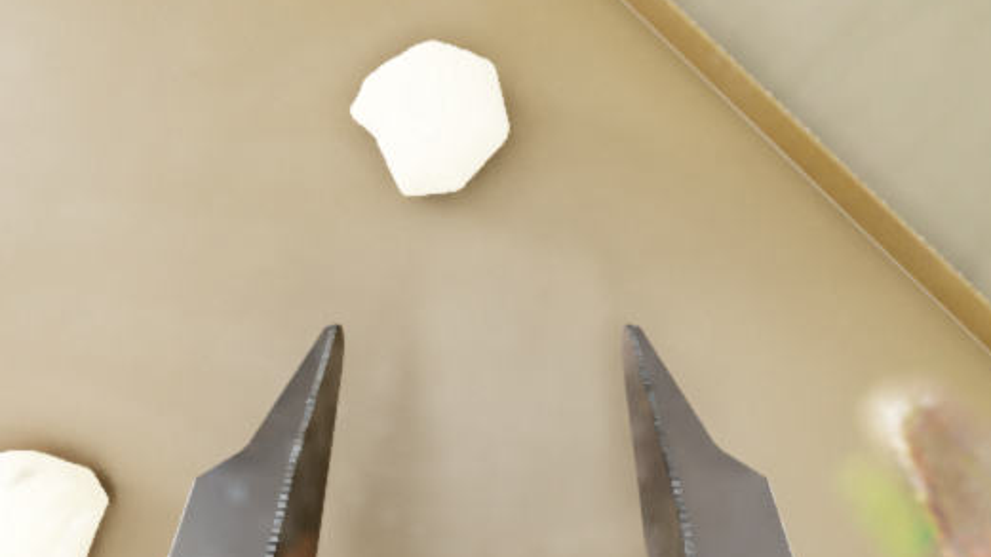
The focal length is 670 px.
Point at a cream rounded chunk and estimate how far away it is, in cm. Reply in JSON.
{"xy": [430, 90], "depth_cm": 16.7}
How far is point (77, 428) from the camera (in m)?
0.18
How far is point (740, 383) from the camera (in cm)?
18.1
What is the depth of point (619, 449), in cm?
17.9
